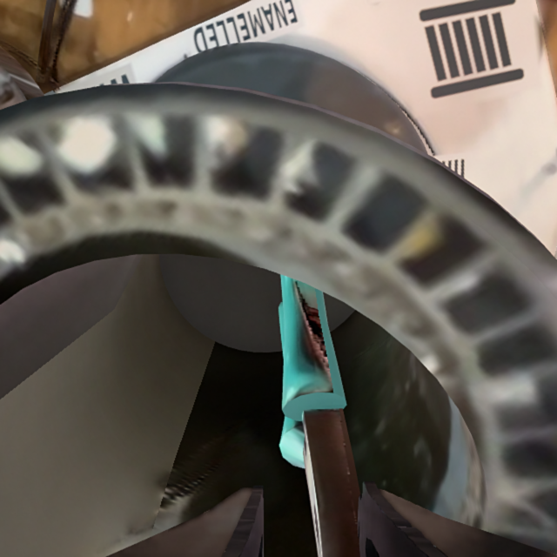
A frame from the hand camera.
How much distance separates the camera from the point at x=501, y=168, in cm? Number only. 27.5
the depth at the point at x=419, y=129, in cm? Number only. 27.0
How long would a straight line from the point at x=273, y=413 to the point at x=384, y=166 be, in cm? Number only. 17.0
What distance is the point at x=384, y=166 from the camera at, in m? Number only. 0.103
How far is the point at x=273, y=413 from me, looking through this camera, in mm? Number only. 256
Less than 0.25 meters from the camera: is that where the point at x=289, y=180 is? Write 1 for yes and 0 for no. 1
